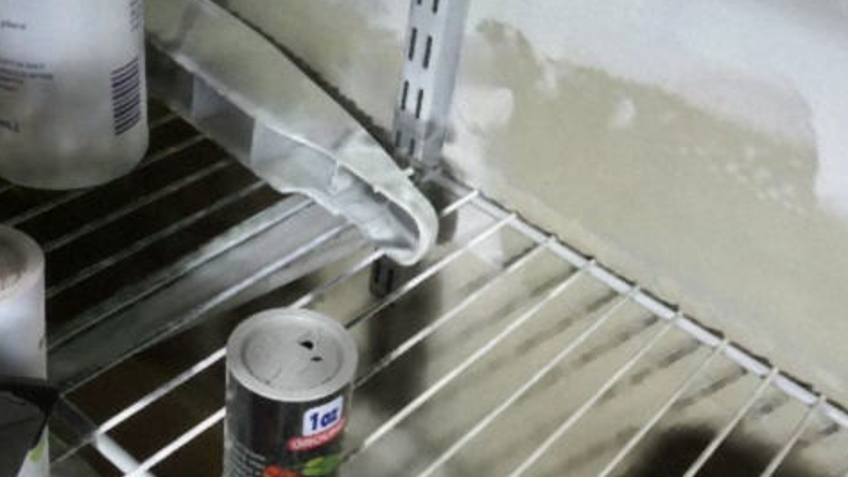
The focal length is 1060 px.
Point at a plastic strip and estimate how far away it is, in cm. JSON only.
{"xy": [314, 140], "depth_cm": 51.5}
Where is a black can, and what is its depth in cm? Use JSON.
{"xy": [293, 449], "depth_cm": 32.0}
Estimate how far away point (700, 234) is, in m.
0.52
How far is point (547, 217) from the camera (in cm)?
57.7
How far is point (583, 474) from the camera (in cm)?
65.1
